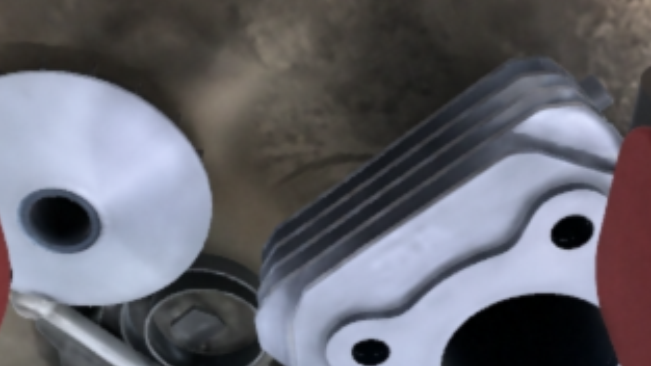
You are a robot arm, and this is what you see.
The surface at x=493, y=132 lies at roughly 7.4 inches from the camera.
The surface at x=123, y=92 is at a depth of 9.5 inches.
Relative to the camera, the surface at x=371, y=213 sits at a depth of 7.9 inches.
The actual distance between the surface at x=545, y=233 and the surface at x=288, y=308 is close to 3.0 inches.
In this image, the depth of the surface at x=500, y=73 is roughly 7.8 inches.
Looking through the camera, the surface at x=550, y=125 is about 6.9 inches away.
Along the camera's viewing axis, the surface at x=545, y=233 is 7.1 inches out.
